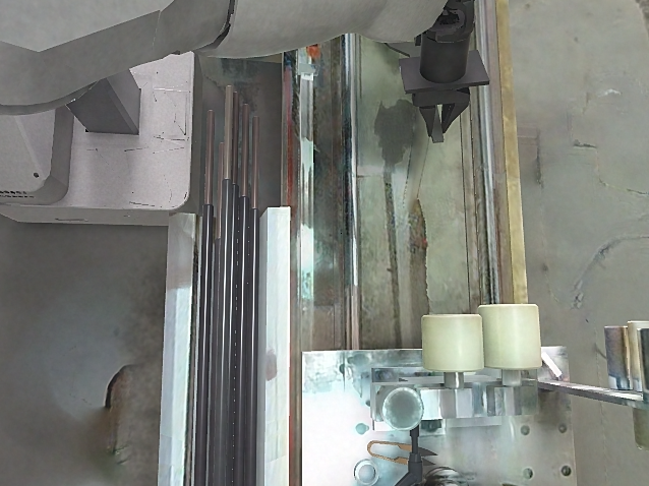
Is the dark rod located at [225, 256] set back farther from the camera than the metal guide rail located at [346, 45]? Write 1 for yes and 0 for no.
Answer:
0
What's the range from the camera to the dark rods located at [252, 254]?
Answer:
647 millimeters
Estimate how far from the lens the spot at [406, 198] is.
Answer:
799 millimeters
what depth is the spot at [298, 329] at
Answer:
748 millimeters
